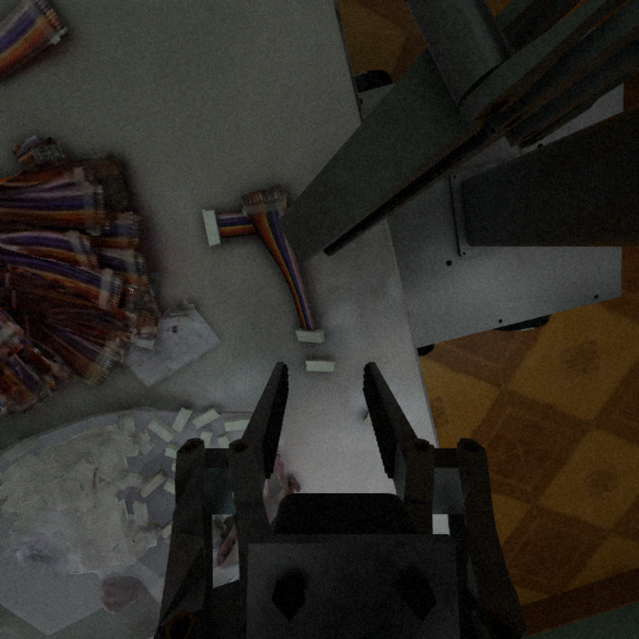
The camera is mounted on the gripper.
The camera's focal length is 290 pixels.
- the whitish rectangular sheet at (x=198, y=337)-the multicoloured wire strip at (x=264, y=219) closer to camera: the multicoloured wire strip
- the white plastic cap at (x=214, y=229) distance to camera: 187 mm
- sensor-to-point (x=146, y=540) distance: 243 mm
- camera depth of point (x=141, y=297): 192 mm
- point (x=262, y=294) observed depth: 205 mm
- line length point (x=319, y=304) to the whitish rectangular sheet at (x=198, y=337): 92 mm
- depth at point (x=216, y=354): 214 mm
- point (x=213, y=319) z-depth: 208 mm
